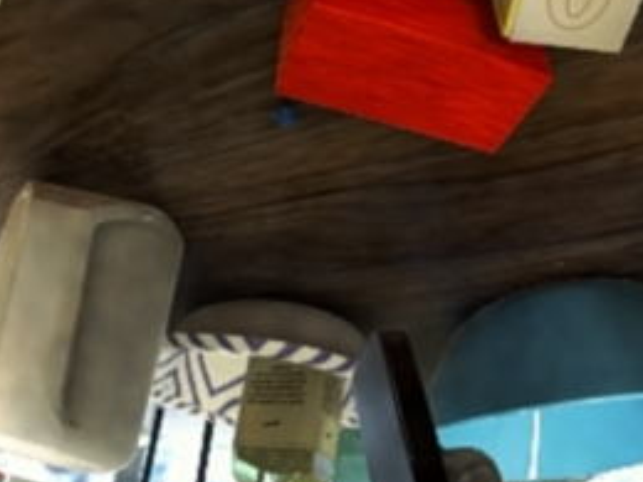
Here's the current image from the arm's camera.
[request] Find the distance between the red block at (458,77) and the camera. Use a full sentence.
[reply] From the viewpoint of this photo, the red block at (458,77) is 5.5 inches away.
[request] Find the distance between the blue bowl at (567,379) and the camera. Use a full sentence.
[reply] From the viewpoint of this photo, the blue bowl at (567,379) is 9.1 inches away.
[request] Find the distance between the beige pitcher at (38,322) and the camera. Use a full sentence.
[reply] From the viewpoint of this photo, the beige pitcher at (38,322) is 7.2 inches away.
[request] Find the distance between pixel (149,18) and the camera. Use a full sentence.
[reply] From the viewpoint of this photo, pixel (149,18) is 6.4 inches away.
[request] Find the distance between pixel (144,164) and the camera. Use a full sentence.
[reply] From the viewpoint of this photo, pixel (144,164) is 8.8 inches away.
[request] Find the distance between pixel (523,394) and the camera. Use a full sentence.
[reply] From the viewpoint of this photo, pixel (523,394) is 9.2 inches away.
